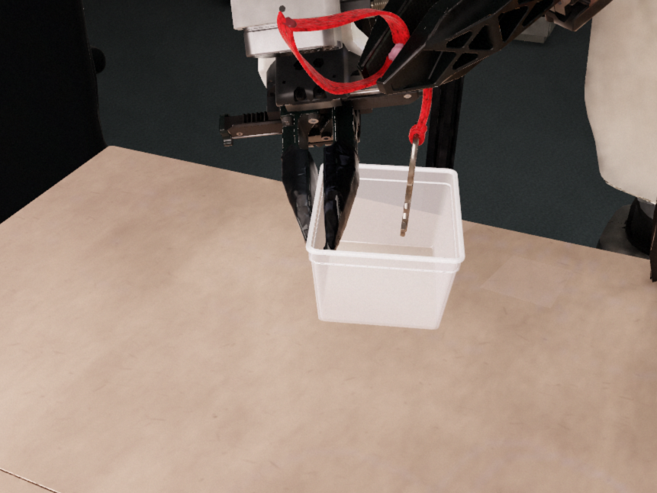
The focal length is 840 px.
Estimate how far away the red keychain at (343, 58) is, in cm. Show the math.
Physical size ~ 2.7 cm
Endpoints: (342, 12), (345, 93)
Apparent size = sqrt((345 - 342)**2 + (93 - 12)**2) = 81 px
Distance from the camera = focal length * physical size / apparent size = 840 * 2.7 / 81 = 28.0 cm
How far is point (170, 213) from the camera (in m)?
0.716
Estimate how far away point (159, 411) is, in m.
0.520
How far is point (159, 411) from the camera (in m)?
0.520
